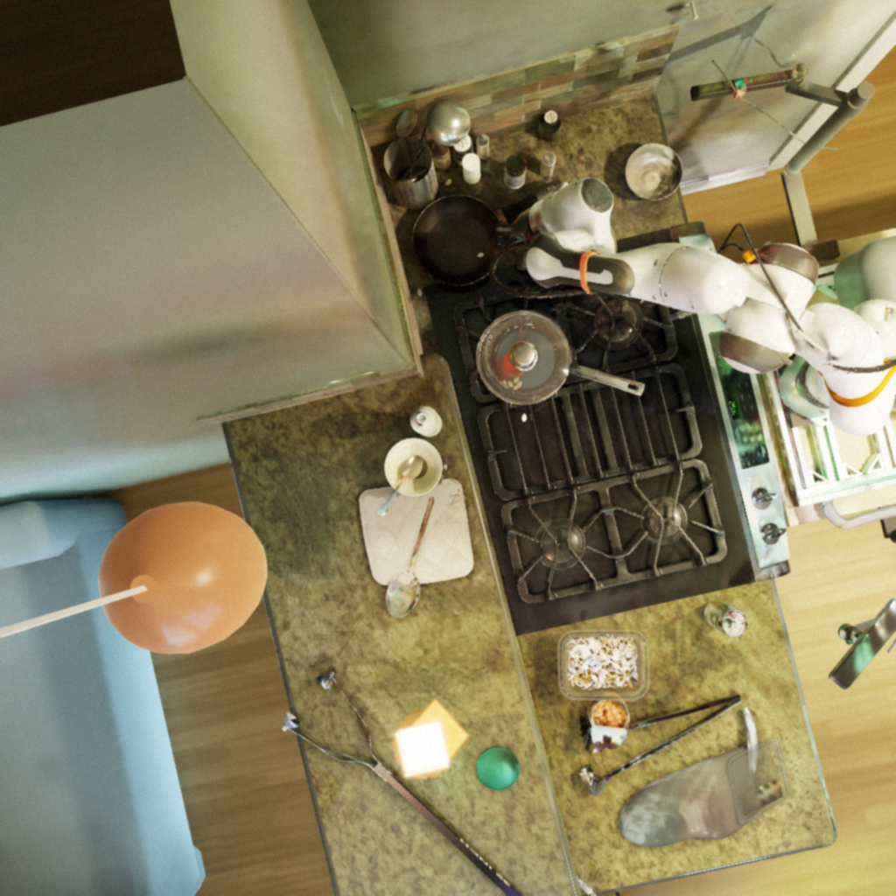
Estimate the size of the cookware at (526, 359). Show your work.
Physical size: about 19.3 cm
Edges: (490, 323), (557, 391)
Size in the image = sqrt((557 - 490)^2 + (391 - 323)^2) = 95 px
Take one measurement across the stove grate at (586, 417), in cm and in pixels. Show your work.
Physical size: about 21.0 cm
Edges: (578, 383), (601, 479)
Size in the image = sqrt((601 - 578)^2 + (479 - 383)^2) = 99 px
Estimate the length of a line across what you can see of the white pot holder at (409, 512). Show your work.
Physical size: about 21.3 cm
Edges: (364, 540), (468, 526)
Size in the image = sqrt((468 - 364)^2 + (540 - 526)^2) = 105 px
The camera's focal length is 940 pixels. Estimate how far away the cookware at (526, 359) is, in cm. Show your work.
Distance = focal length * physical size / size in the image = 940 * 19.3 / 95 = 191.0 cm
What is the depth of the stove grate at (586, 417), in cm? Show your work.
Distance = focal length * physical size / size in the image = 940 * 21.0 / 99 = 199.4 cm
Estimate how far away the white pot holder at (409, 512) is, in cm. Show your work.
Distance = focal length * physical size / size in the image = 940 * 21.3 / 105 = 190.7 cm
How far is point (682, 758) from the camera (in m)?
2.025
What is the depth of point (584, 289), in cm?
169.1
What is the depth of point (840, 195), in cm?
295.0
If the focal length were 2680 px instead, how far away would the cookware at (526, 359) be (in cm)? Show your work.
Distance = focal length * physical size / size in the image = 2680 * 19.3 / 95 = 544.5 cm
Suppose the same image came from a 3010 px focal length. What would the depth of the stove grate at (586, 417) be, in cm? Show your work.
Distance = focal length * physical size / size in the image = 3010 * 21.0 / 99 = 638.5 cm
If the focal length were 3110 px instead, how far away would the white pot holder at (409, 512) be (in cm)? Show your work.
Distance = focal length * physical size / size in the image = 3110 * 21.3 / 105 = 630.9 cm
